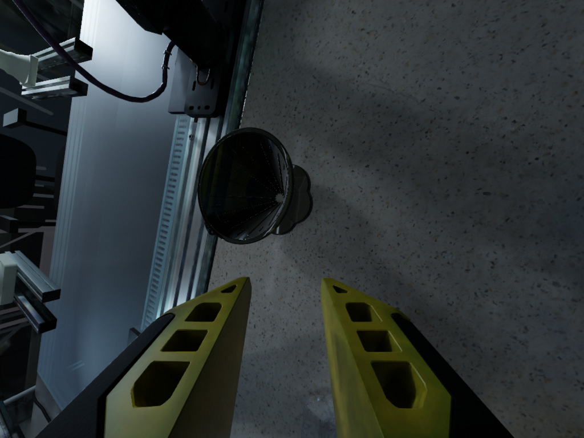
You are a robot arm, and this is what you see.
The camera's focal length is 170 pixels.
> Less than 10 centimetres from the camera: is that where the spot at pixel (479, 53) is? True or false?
False.
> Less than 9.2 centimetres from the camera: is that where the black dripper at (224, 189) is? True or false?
False.
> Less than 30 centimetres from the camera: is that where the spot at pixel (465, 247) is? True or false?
True.
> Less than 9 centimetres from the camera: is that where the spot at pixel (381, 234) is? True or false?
False.
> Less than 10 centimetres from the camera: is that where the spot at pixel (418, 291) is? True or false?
False.
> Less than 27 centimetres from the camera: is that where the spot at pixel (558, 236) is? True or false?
True.
